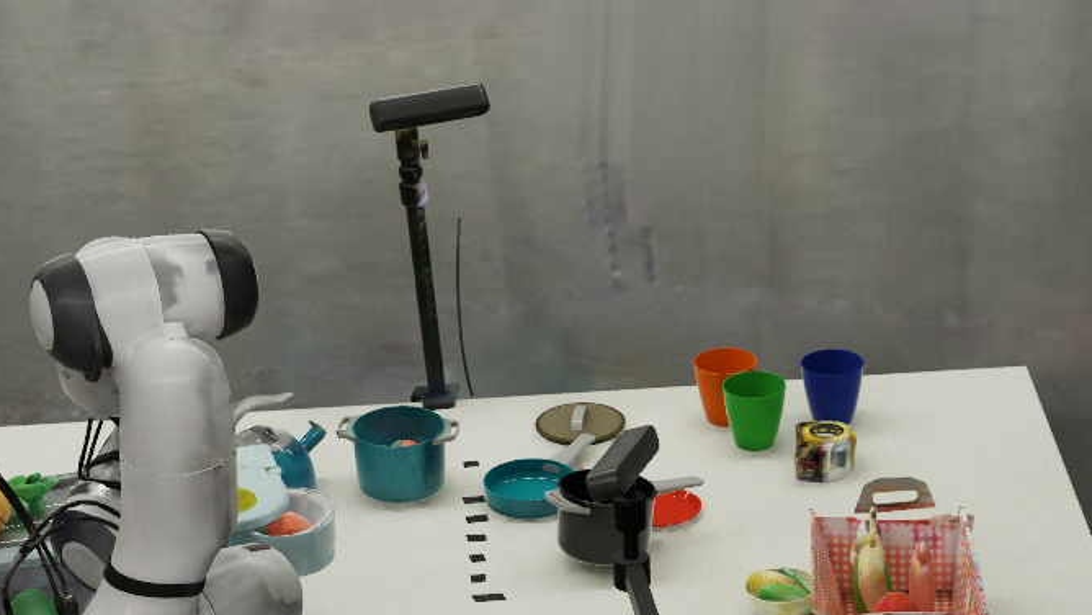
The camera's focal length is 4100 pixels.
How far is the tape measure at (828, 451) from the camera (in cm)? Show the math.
Actual span ~ 7.6 cm
Edges: (794, 451), (854, 451)
Apparent span = 854 - 794 = 60 px
Distance = focal length * actual span / apparent span = 4100 * 7.6 / 60 = 519.3 cm
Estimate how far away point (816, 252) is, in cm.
544.0
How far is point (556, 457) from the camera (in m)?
4.978
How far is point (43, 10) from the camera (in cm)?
524.6
